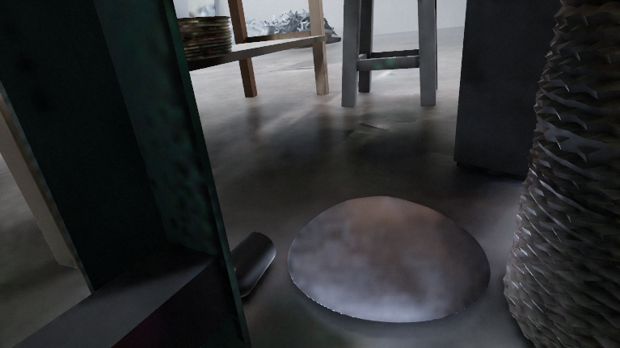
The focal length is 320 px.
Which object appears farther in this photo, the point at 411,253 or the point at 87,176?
the point at 411,253

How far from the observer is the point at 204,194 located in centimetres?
16.3

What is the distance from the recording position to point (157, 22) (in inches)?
5.29

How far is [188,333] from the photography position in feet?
0.533

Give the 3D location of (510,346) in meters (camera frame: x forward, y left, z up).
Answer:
(0.272, -0.169, -0.146)

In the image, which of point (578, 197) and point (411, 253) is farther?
point (411, 253)

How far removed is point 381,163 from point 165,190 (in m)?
0.523

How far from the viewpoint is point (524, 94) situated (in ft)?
1.574

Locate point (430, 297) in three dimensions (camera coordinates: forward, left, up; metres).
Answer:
(0.317, -0.118, -0.121)

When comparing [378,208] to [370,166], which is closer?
[378,208]

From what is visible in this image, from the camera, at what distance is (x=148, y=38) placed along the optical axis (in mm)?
140

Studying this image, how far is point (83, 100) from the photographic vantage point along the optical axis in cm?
14.8

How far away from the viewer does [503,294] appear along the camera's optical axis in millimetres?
323

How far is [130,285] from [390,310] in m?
0.231

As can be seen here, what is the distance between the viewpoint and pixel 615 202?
0.603 ft

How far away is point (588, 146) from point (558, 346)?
0.154 m

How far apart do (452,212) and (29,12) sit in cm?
47.6
